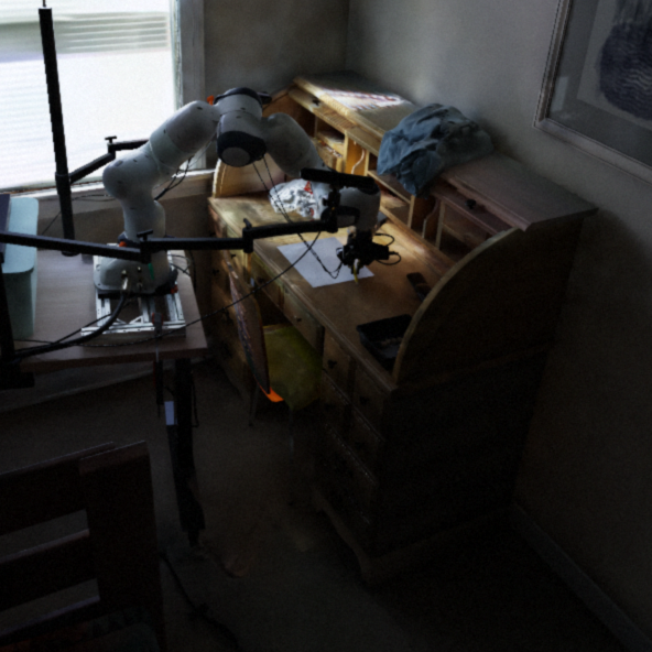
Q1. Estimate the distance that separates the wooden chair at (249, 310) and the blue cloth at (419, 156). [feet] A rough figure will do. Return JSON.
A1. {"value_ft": 2}

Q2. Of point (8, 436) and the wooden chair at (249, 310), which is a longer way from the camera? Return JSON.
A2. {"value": "point (8, 436)"}

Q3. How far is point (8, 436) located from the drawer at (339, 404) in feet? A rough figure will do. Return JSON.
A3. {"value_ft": 4}

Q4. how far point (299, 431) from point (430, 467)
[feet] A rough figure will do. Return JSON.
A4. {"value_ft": 3}

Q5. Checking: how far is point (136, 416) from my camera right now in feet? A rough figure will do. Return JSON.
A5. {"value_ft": 10}

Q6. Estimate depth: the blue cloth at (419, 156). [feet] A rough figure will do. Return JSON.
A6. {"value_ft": 7}

